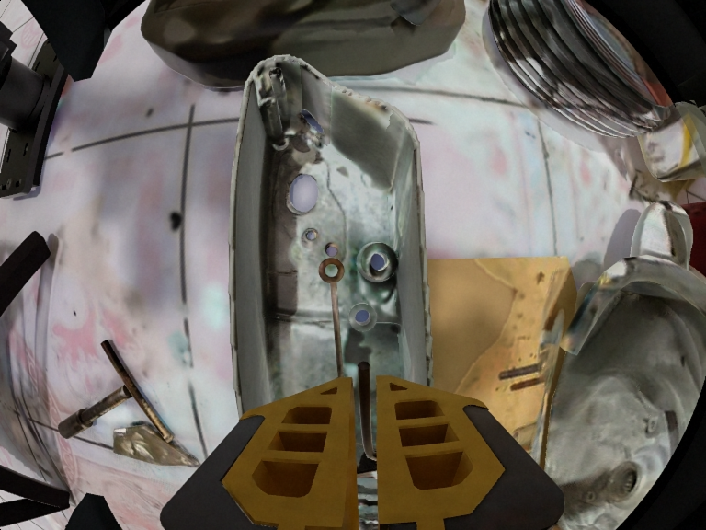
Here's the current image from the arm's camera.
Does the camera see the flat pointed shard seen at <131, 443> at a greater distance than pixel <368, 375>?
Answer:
yes
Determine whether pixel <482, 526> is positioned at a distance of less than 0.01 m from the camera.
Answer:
no
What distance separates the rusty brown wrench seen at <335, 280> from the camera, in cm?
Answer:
Looks like 18.6 cm.
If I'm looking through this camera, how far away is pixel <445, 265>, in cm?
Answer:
Roughly 20.3 cm from the viewpoint.
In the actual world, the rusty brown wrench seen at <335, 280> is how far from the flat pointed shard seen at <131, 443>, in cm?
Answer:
Looks like 23.6 cm.
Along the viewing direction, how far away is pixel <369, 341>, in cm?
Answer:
20.0 cm from the camera.
